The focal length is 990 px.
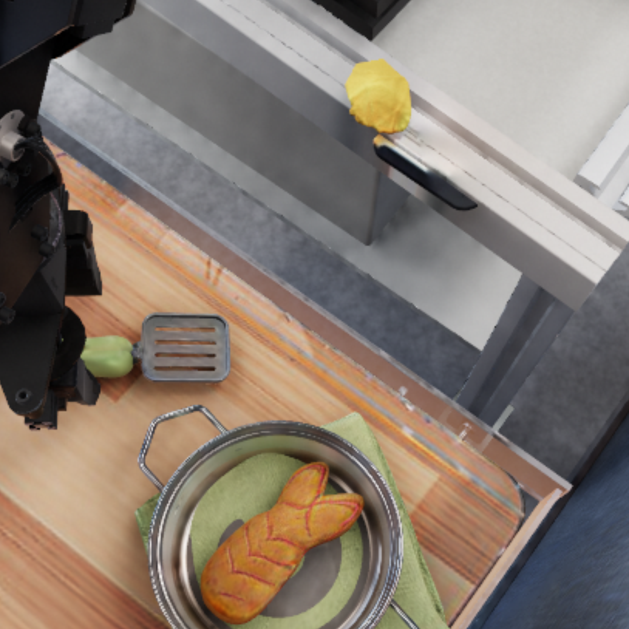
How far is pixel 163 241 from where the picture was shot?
18.84 inches

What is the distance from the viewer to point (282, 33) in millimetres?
526

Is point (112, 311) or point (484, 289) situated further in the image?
point (484, 289)

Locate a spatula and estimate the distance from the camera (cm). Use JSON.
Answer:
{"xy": [99, 362], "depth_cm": 44.1}

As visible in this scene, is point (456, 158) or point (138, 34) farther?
point (138, 34)

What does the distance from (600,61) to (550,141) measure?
0.207 ft

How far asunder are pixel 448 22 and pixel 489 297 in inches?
13.33

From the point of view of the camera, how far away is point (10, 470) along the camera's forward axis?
1.441ft

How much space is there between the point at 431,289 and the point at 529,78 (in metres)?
0.327

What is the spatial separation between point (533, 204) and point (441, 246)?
1.295 feet

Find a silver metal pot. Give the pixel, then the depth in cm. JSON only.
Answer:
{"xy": [356, 478], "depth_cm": 42.1}

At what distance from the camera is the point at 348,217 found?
33.72 inches

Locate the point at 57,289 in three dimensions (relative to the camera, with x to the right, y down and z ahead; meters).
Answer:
(-0.092, -0.009, 0.362)

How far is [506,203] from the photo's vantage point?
0.492m

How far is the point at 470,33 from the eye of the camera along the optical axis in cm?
57.6

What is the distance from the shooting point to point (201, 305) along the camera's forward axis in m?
0.467

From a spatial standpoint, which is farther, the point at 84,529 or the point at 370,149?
the point at 370,149

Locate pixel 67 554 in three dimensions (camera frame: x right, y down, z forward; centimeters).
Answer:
(-10.5, 10.3, 42.7)

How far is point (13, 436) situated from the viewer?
44.5 cm
